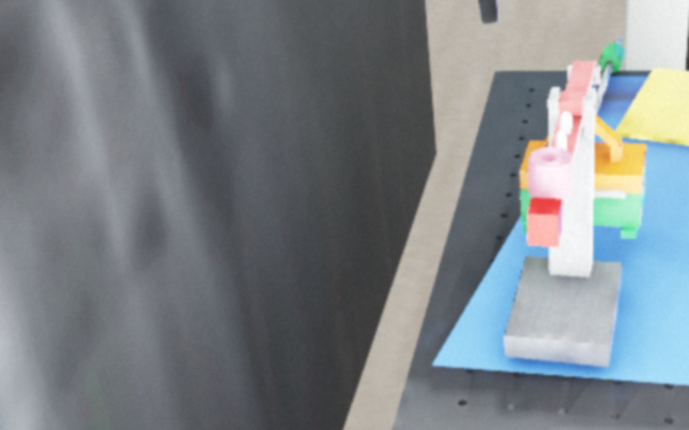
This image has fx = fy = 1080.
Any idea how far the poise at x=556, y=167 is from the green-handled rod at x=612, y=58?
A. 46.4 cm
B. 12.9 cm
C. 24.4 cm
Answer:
A
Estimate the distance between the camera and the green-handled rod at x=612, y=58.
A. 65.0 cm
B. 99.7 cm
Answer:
B
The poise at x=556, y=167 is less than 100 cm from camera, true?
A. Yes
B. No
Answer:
A
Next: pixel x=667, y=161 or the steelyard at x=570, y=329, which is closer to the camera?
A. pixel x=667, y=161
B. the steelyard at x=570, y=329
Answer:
B
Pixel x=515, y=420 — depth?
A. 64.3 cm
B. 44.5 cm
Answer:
A
